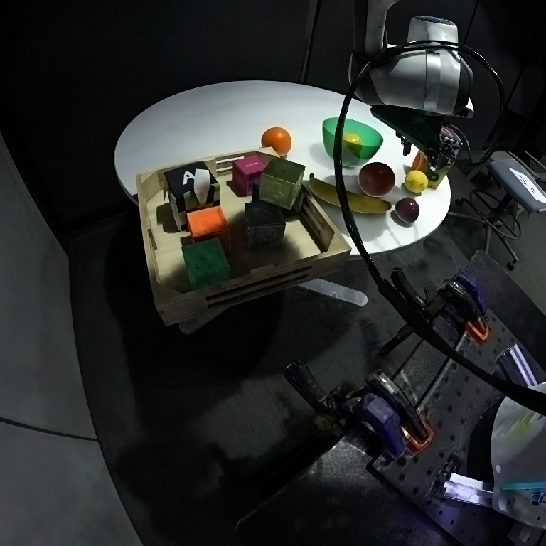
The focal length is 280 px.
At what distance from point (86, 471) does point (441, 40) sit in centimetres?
131.4

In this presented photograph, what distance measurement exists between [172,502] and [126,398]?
44.5cm

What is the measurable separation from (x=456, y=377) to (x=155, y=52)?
1418 mm

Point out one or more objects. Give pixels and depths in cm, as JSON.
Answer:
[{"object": "yellow banana", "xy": [376, 207], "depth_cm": 50.7}, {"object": "grey block", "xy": [269, 229], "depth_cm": 41.0}, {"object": "chair", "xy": [508, 184], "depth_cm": 116.4}, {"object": "red apple", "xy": [375, 175], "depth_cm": 51.0}, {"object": "light green cube", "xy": [279, 176], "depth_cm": 39.0}]

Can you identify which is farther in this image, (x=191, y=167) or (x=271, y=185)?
(x=191, y=167)

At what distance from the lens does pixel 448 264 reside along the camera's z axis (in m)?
1.493

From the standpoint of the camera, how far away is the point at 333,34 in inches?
41.21

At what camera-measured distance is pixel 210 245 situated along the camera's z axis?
369 mm

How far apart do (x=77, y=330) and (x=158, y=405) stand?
1.762ft

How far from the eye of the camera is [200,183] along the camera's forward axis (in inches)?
14.88

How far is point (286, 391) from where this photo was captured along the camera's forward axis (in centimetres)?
101.3

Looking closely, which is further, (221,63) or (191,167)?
(221,63)

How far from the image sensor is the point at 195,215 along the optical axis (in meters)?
0.400

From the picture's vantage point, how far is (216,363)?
1.053m

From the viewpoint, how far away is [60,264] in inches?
43.20

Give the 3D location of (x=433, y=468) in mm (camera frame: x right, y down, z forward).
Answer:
(174, 213, 213)

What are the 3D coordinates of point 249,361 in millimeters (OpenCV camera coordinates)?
(-93, 355, 1072)

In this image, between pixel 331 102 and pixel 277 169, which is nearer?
pixel 277 169
